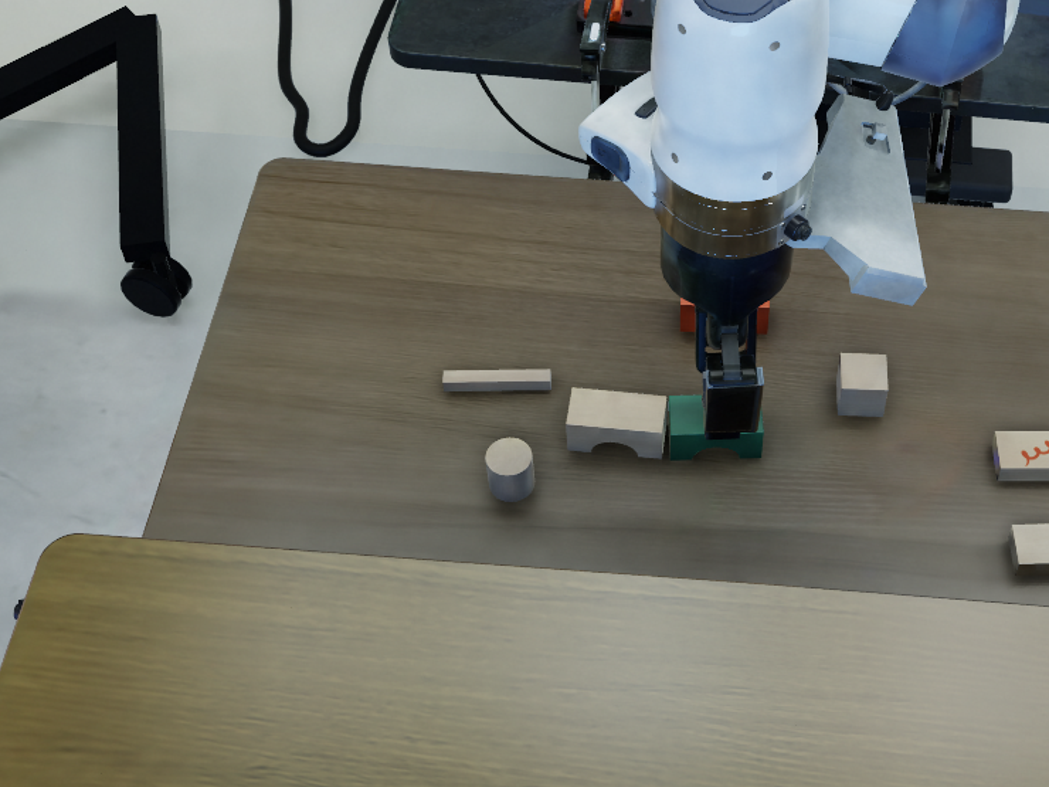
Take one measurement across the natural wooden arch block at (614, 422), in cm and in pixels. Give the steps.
Physical size ≈ 6.3 cm
Endpoints: (567, 418), (666, 427)
Size in the image = √((666 - 567)² + (427 - 418)²) = 99 px
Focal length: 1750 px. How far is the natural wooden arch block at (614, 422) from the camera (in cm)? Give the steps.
Distance = focal length · physical size / size in the image = 1750 · 6.3 / 99 = 111.4 cm
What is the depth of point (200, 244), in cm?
213.7
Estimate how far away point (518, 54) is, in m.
1.31
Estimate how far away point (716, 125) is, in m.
0.84
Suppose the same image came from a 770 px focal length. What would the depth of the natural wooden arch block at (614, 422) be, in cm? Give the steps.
Distance = focal length · physical size / size in the image = 770 · 6.3 / 99 = 49.0 cm
